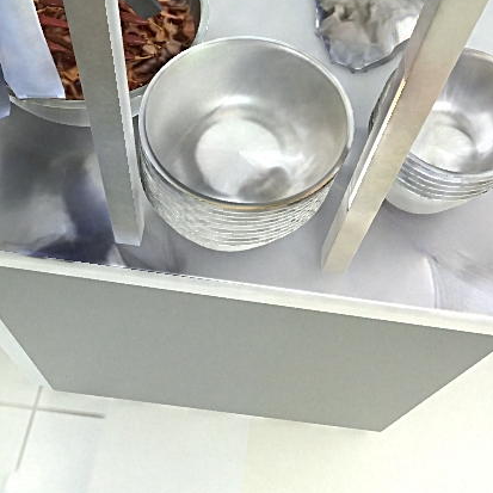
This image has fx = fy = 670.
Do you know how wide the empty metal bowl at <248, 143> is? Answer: My estimate is 16.9 centimeters.
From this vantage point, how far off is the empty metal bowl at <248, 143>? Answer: Depth: 59.0 centimeters.
